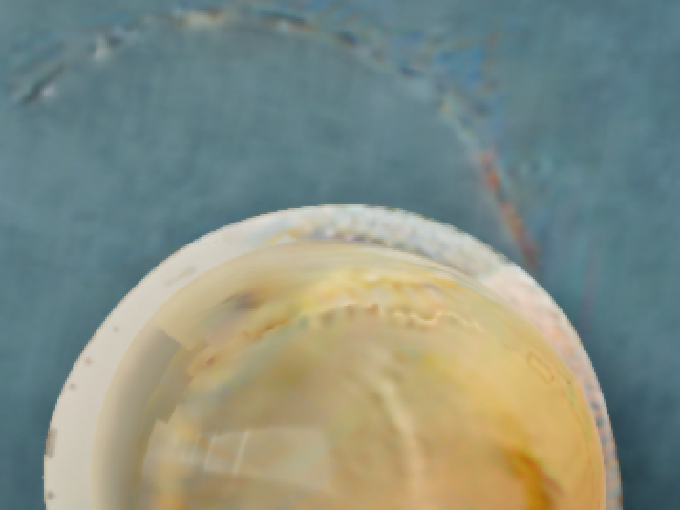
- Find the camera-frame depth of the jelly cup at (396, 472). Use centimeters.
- 16.5 centimeters or so.
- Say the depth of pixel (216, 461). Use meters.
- Pixel (216, 461) sits about 0.163 meters away.
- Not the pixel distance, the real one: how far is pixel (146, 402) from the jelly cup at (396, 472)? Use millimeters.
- roughly 34 millimeters
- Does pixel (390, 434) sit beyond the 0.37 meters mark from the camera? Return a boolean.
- false
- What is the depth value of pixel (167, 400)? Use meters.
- Close to 0.168 meters.
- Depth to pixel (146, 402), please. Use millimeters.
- Approximately 171 millimeters.
